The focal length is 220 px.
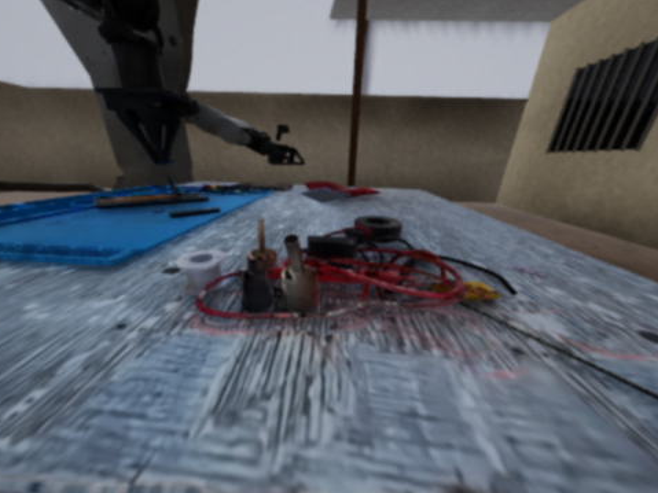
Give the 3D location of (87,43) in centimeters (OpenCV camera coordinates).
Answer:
(-70.2, -58.8, 67.9)

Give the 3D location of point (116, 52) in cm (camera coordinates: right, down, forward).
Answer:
(-29.9, -27.0, 32.7)

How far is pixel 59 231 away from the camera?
26.4 cm

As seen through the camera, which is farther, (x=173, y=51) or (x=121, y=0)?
(x=173, y=51)

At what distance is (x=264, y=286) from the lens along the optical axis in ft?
0.465

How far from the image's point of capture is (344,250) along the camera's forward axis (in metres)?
0.194

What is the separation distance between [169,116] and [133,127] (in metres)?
0.055

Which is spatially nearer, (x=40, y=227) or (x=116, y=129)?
(x=40, y=227)

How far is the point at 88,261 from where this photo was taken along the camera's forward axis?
0.193m

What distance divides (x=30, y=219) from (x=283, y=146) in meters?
0.717

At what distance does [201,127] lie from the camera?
0.980 m

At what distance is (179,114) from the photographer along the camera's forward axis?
1.259 feet

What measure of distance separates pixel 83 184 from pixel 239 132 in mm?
521

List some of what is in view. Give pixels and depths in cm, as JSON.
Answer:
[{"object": "metallic nozzle", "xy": [293, 278], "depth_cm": 13.8}, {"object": "black nozzle", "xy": [253, 293], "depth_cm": 13.9}, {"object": "white wire spool", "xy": [209, 269], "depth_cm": 15.9}, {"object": "blue silicone repair mat", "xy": [30, 234], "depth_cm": 25.3}]

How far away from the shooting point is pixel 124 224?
297 mm

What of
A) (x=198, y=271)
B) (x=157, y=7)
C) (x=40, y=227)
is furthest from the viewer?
(x=157, y=7)

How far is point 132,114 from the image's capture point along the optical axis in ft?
1.170

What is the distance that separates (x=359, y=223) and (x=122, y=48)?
0.411 metres
